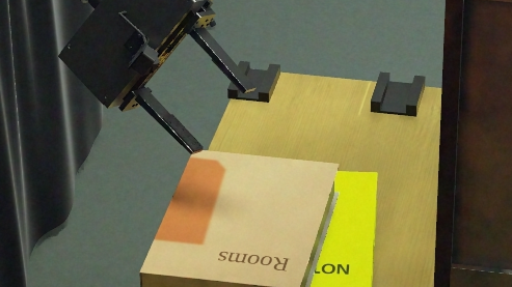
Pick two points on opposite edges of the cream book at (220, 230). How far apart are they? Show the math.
Physical span: about 18.2 cm
Opposite edges: (161, 224), (323, 242)
Span in pixels = sqrt((323 - 161)^2 + (242 - 224)^2) = 163 px
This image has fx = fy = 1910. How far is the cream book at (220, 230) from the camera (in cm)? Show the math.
Distance = focal length * physical span / span in pixels = 1910 * 18.2 / 163 = 213.3 cm
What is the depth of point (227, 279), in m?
1.984
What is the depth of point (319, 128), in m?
2.380
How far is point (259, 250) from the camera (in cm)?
202.7
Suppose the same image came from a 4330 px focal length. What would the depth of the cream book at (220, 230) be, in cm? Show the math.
Distance = focal length * physical span / span in pixels = 4330 * 18.2 / 163 = 483.5 cm
